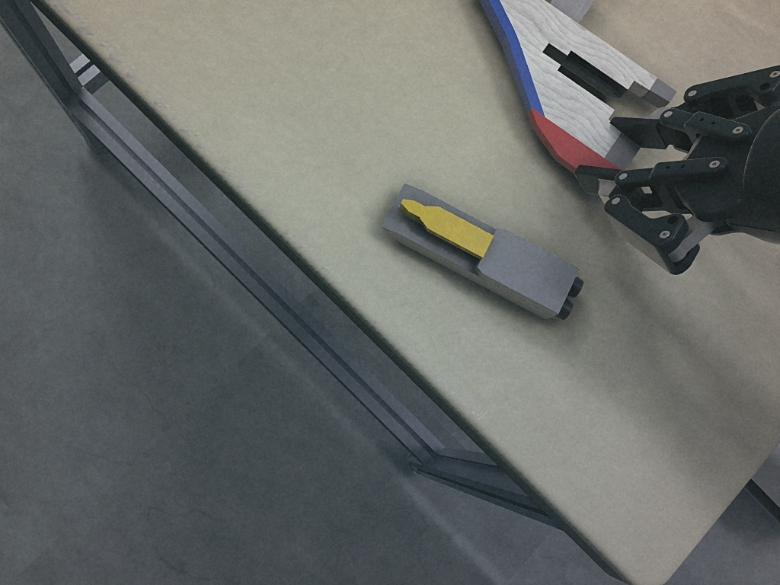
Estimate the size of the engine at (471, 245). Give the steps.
Physical size ≈ 12.3 cm
Edges: (393, 204), (567, 296)
Size in the image = √((567 − 393)² + (296 − 204)²) = 197 px
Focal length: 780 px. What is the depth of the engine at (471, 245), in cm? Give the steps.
Depth = focal length × physical size / size in the image = 780 × 12.3 / 197 = 48.7 cm
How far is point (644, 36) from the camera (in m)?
0.554
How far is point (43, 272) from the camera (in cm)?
135.5
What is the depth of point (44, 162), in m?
1.387
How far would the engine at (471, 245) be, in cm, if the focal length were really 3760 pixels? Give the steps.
Depth = focal length × physical size / size in the image = 3760 × 12.3 / 197 = 234.8 cm
